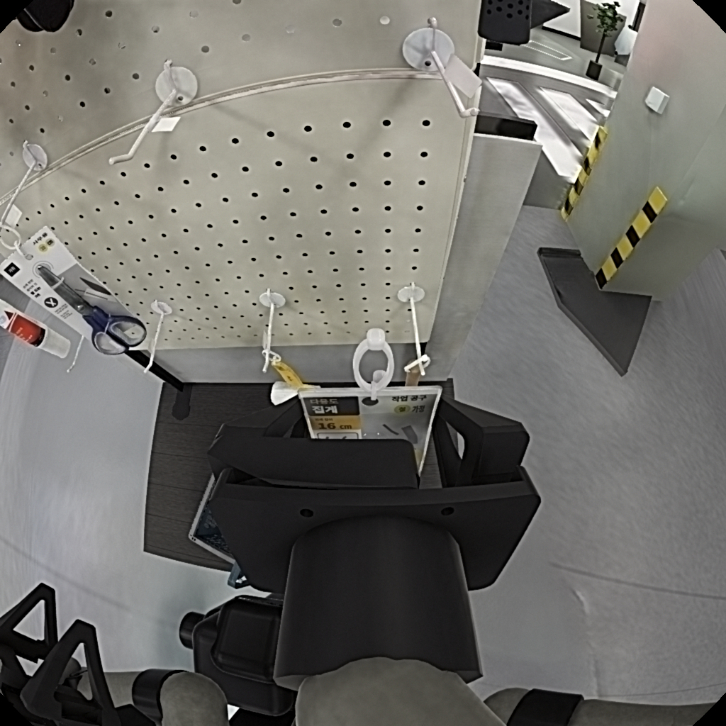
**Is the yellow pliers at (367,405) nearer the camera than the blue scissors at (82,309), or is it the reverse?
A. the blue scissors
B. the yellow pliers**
B

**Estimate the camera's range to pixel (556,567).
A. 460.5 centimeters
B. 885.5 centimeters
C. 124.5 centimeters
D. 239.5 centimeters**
C

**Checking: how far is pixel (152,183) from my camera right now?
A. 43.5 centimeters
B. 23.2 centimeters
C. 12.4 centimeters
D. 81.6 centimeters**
B

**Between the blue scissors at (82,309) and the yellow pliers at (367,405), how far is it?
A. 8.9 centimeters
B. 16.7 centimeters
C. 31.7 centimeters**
C

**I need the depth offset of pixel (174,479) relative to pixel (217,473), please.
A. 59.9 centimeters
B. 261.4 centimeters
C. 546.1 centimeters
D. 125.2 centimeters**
A

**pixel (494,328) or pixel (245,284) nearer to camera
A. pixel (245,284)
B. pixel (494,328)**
A

